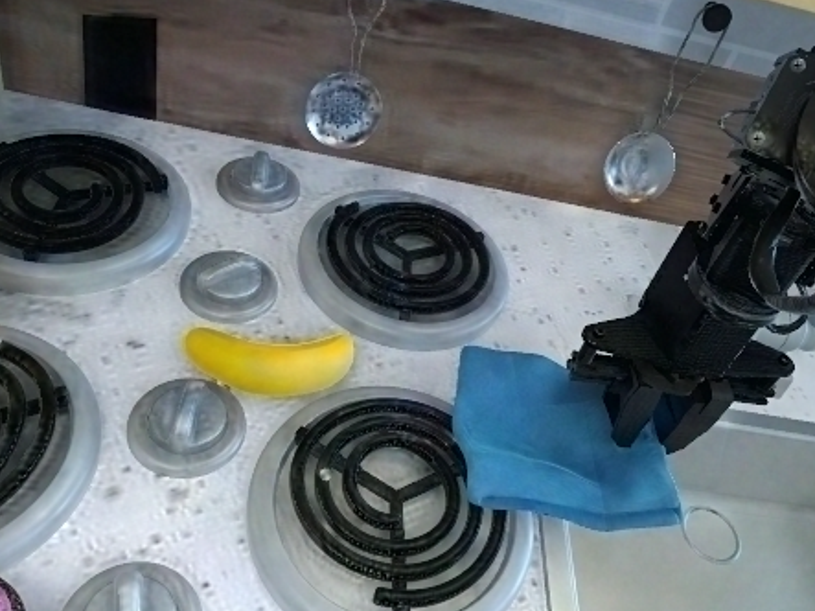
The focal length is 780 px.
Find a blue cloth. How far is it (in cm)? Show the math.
Position in the image: (527, 403)
Opposite edges: (452, 418), (667, 463)
Span in the image = sqrt((667 - 452)^2 + (463 - 418)^2) = 220 px
True span: about 10.3 cm
Distance from the camera = focal length * true span / span in the image = 780 * 10.3 / 220 = 36.5 cm
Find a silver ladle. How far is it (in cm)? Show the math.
Position in the image: (635, 177)
Opposite edges: (603, 168), (675, 168)
Span in the image = 675 - 603 = 72 px
True span: about 5.2 cm
Distance from the camera = focal length * true span / span in the image = 780 * 5.2 / 72 = 56.3 cm
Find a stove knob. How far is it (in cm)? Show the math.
Position in the image: (230, 273)
Opposite edges: (197, 279), (260, 279)
Span in the image = 260 - 197 = 63 px
True span: about 3.4 cm
Distance from the camera = focal length * true span / span in the image = 780 * 3.4 / 63 = 42.1 cm
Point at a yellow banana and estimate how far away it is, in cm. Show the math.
Position in the image: (326, 367)
Opposite edges: (187, 358), (349, 366)
Span in the image = sqrt((349 - 187)^2 + (366 - 358)^2) = 162 px
True span: about 8.0 cm
Distance from the camera = focal length * true span / span in the image = 780 * 8.0 / 162 = 38.5 cm
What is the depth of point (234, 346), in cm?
38.6
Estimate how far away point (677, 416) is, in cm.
36.6
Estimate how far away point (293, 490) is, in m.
0.34
